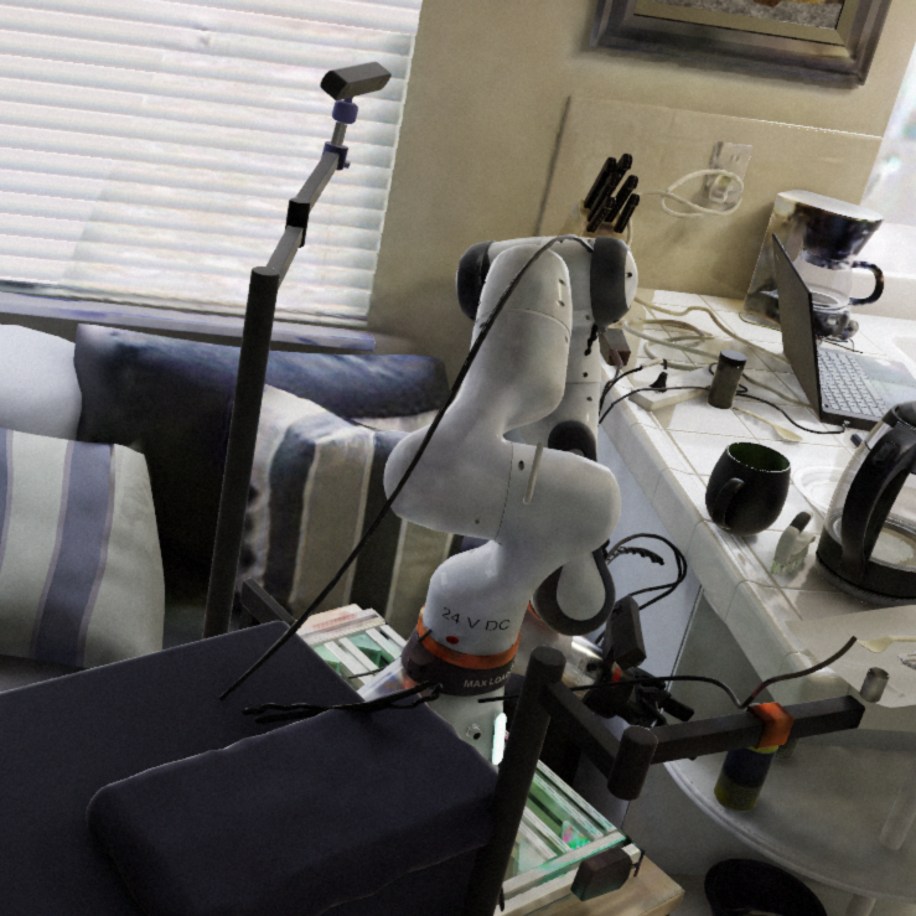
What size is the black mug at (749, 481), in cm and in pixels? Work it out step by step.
Actual size ≈ 13.1 cm
Opposite edges: (732, 534), (762, 445)
Size in pixels = √((762 - 732)² + (534 - 445)²) = 94 px
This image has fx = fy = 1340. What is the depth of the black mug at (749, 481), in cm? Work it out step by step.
Distance from the camera = focal length · actual size / size in pixels = 1340 · 13.1 / 94 = 186.7 cm
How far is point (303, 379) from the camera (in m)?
2.474
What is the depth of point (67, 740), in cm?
131.4
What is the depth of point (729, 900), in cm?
203.7
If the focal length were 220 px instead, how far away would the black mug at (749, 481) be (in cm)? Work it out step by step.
Distance from the camera = focal length · actual size / size in pixels = 220 · 13.1 / 94 = 30.7 cm
